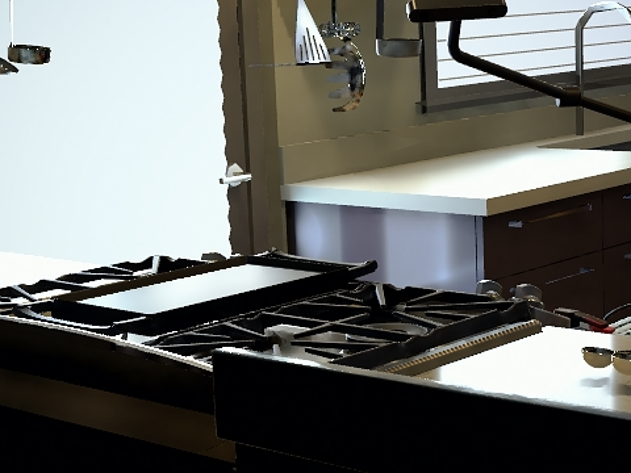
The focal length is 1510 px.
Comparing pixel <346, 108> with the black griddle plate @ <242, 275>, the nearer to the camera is pixel <346, 108>.
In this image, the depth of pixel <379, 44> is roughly 1.86 meters.
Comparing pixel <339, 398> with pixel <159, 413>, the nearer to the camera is pixel <339, 398>.
